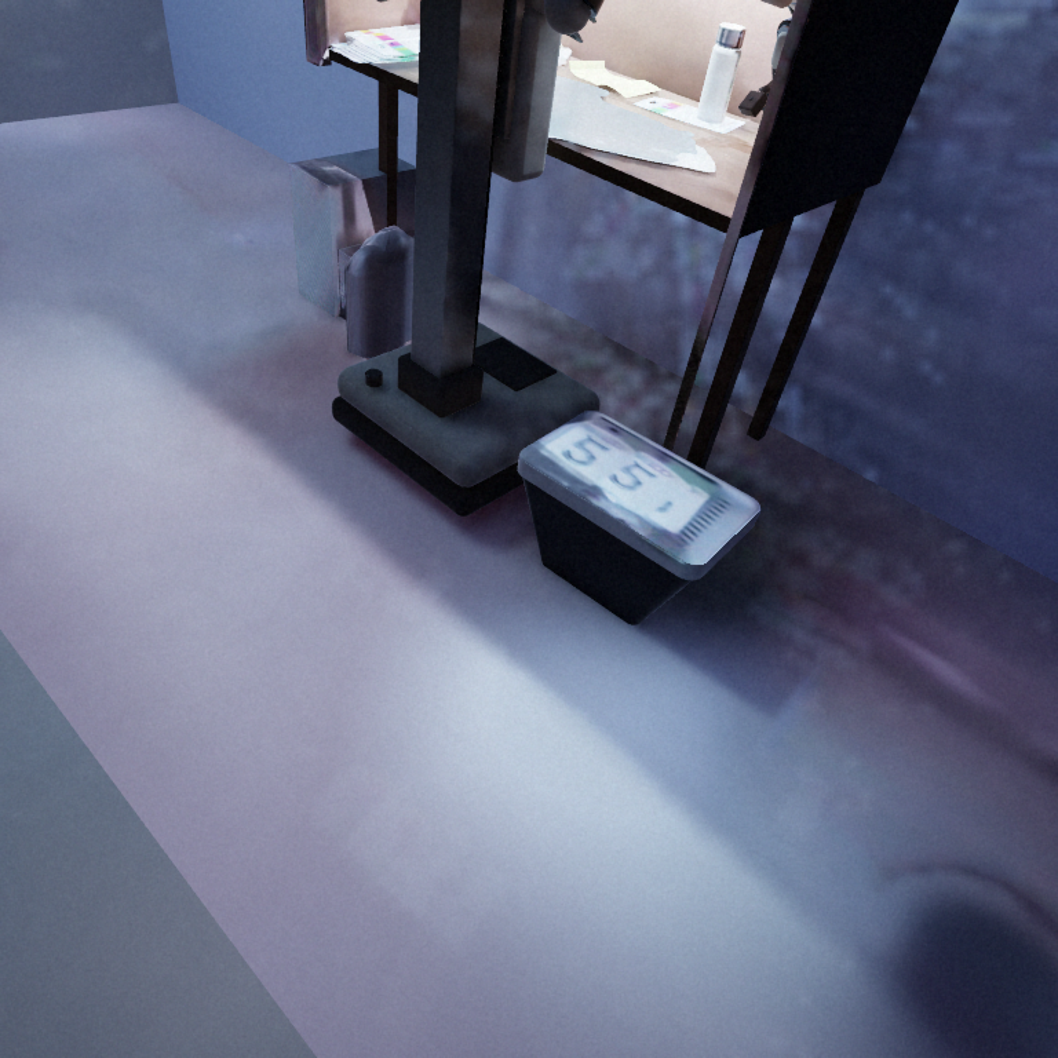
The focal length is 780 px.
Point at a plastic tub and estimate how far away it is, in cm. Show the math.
Pixel: (599, 520)
Edges: (526, 447), (706, 572)
Span in the image = sqrt((706 - 526)^2 + (572 - 447)^2) = 219 px
True span: about 44.2 cm
Distance = focal length * true span / span in the image = 780 * 44.2 / 219 = 157.4 cm
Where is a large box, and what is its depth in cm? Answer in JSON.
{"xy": [320, 210], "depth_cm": 218.9}
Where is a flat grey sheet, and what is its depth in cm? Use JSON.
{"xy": [594, 124], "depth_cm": 163.1}
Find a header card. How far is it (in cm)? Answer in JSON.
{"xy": [668, 110], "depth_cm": 183.3}
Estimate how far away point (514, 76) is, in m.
1.384
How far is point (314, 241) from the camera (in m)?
2.275
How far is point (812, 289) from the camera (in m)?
1.887
